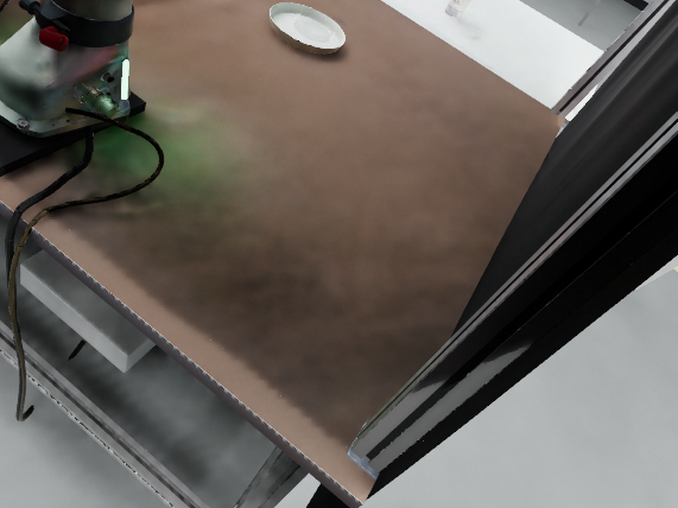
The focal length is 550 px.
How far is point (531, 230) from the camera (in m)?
0.810
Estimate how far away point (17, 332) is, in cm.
80.5
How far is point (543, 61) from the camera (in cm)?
169.9
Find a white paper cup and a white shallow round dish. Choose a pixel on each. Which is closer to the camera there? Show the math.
White paper cup: at (457, 6), depth ≈ 165.3 cm
White shallow round dish: at (279, 23), depth ≈ 125.5 cm
Depths: 125.5 < 165.3
Answer: white shallow round dish
